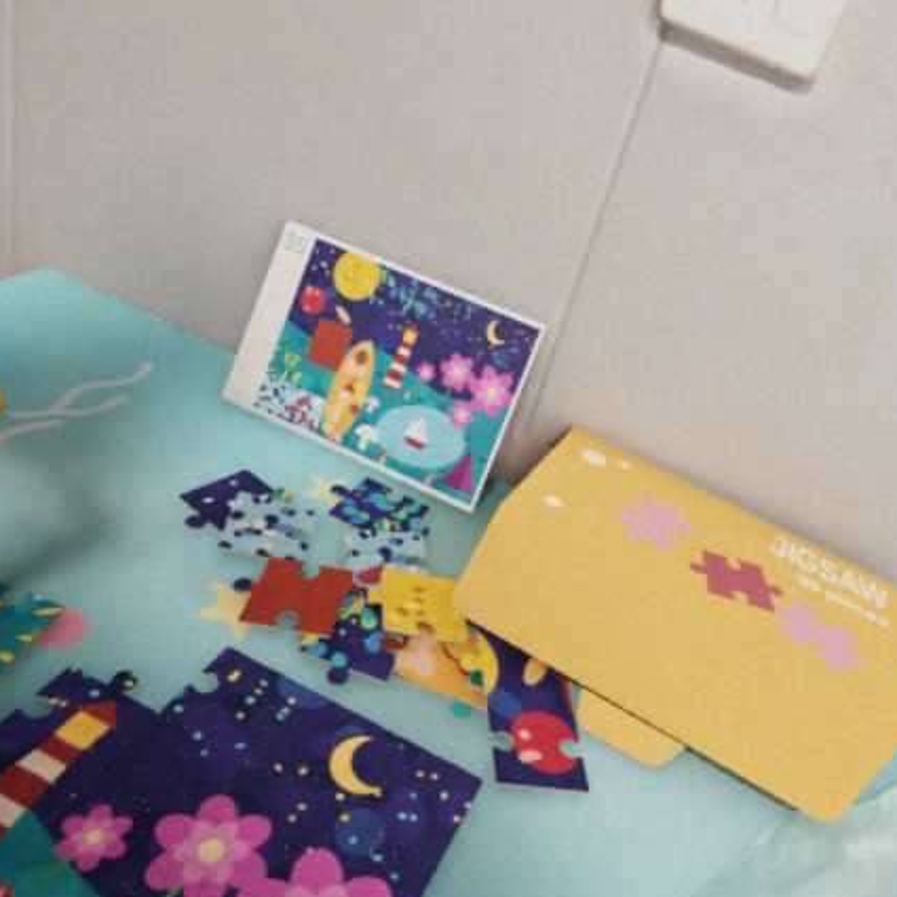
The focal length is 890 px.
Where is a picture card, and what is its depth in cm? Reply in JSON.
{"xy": [357, 338], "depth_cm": 55.4}
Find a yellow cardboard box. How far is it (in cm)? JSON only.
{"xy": [613, 554], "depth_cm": 46.2}
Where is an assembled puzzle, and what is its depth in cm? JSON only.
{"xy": [93, 708], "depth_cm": 36.6}
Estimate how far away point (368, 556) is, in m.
0.48
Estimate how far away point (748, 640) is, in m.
0.44
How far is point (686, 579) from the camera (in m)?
0.46
